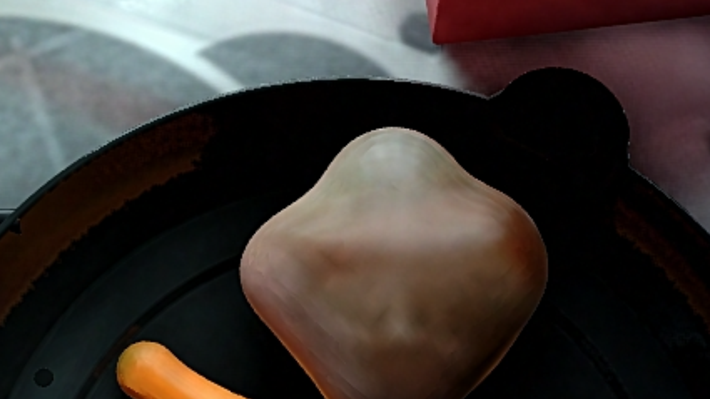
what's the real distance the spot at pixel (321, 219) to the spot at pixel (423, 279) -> My estimate is 0.8 inches.
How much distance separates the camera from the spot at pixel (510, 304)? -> 7.8 inches.
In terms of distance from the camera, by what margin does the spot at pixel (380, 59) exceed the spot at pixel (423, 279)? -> The spot at pixel (380, 59) is farther by 1.9 inches.
